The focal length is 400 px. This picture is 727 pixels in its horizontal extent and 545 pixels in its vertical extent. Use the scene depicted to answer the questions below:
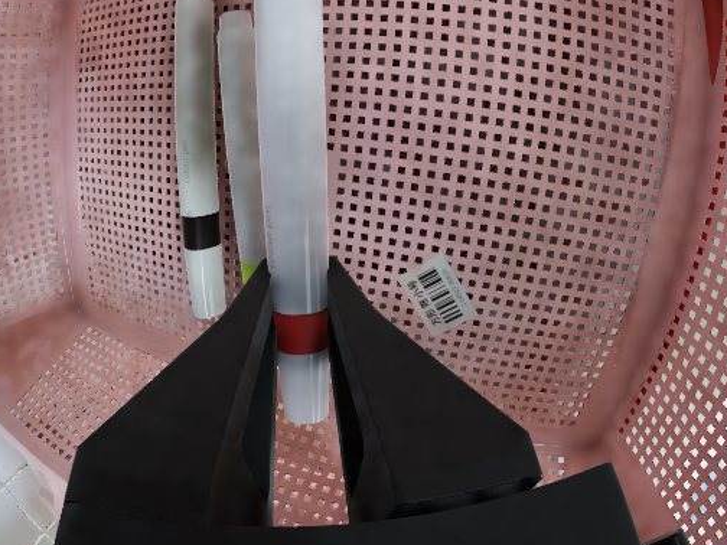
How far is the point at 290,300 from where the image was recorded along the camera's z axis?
0.10 meters

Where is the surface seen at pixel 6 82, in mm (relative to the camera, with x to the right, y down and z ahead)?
(-165, -84, 115)

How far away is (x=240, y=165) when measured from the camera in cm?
12.1

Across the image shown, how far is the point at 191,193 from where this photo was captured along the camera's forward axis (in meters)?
0.13

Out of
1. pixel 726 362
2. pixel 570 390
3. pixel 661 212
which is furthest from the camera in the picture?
pixel 570 390

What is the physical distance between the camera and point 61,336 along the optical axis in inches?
6.91

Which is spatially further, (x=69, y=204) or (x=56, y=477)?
(x=69, y=204)

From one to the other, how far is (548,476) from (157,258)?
19.4 centimetres

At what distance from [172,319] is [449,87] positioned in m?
0.15

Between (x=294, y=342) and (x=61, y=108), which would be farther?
(x=61, y=108)

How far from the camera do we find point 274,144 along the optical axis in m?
0.08

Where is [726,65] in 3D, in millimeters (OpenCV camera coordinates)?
(126, -61, 82)

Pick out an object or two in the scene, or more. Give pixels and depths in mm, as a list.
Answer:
- white marker [299, 365]: 106 mm

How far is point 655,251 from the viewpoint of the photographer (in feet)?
0.38

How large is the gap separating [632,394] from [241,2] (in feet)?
0.70

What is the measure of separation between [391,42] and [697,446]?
0.17 m

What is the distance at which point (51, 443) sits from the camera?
129mm

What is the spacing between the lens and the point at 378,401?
53mm
